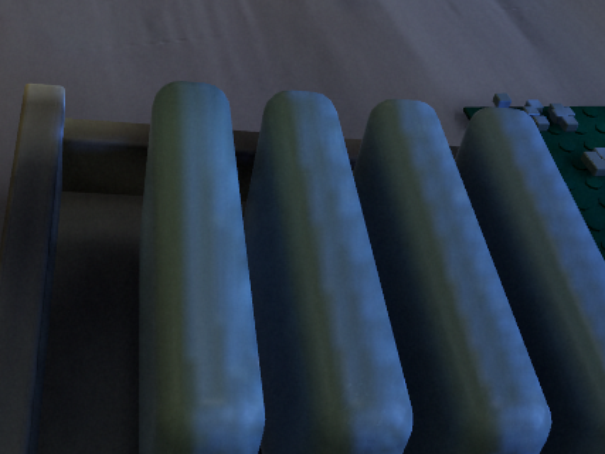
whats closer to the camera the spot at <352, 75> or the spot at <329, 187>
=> The spot at <329, 187>.
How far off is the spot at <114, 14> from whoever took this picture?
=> 11.1 in.
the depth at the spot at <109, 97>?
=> 9.9 in.
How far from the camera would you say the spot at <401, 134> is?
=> 6.8 in.
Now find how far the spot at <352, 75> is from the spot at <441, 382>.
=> 6.2 in.
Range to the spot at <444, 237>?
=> 6.0 in.
